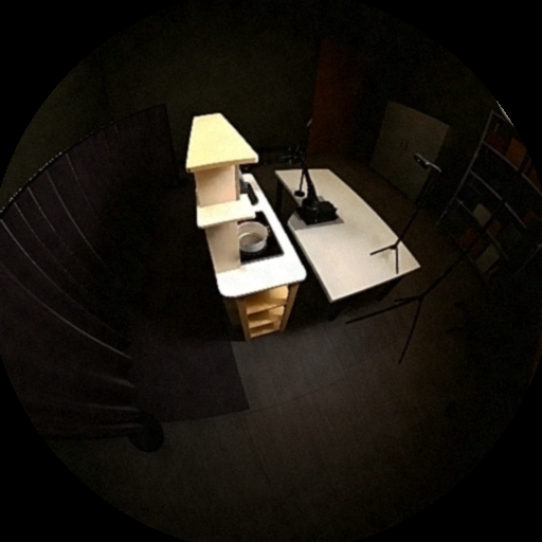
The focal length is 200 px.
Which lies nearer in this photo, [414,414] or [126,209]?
[414,414]

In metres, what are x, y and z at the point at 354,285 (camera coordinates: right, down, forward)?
(0.356, 0.061, 0.783)

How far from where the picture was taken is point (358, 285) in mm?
784

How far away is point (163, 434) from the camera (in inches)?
26.13

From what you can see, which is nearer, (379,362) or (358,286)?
(358,286)

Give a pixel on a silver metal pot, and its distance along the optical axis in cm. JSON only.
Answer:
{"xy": [249, 237], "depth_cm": 73.8}

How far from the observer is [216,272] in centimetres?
62.9

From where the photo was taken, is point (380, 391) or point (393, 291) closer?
point (380, 391)

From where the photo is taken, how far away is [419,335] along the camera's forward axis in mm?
1069

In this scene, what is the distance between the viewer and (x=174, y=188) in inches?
78.44

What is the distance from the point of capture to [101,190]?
86.5cm

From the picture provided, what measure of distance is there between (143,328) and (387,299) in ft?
5.546

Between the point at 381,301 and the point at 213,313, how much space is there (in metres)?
1.148

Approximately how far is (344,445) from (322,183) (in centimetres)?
168.3

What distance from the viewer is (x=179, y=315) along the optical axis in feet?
3.599

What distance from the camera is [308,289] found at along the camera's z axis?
1270mm

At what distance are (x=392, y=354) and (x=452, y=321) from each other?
803 millimetres

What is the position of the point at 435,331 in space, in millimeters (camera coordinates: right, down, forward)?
(1270, 470, 1076)
